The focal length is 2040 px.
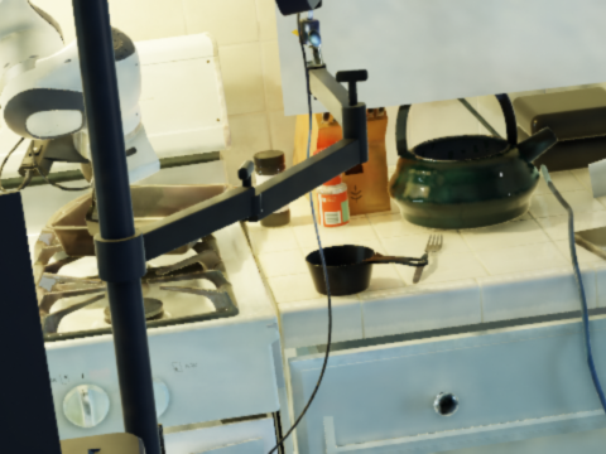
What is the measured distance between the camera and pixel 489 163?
283.9 cm

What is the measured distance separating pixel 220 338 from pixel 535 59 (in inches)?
25.05

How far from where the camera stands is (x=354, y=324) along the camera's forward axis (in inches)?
102.91

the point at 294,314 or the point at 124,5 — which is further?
the point at 124,5

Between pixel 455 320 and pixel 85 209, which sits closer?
pixel 455 320

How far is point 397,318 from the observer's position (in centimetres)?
261.9

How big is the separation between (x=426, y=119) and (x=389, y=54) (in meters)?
0.411

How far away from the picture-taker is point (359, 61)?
2.806 meters

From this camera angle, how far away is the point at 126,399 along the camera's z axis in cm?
195.7

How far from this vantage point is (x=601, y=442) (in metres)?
2.731

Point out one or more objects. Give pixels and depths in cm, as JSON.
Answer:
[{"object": "stove knob", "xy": [86, 397], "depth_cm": 251.9}, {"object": "burner grate", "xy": [225, 300], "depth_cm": 261.1}, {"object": "dark kettle", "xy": [484, 165], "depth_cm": 283.5}]

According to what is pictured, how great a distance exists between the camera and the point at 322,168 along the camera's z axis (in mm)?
2183

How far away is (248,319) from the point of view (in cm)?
256.1

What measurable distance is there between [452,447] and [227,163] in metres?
0.735

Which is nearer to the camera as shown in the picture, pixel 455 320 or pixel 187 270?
pixel 455 320

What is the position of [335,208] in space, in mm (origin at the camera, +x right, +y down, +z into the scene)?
(46, -26, 2920)

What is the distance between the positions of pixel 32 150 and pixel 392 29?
21.08 inches

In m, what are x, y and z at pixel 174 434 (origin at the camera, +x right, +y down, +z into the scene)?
(-0.161, 0.262, 2.571)
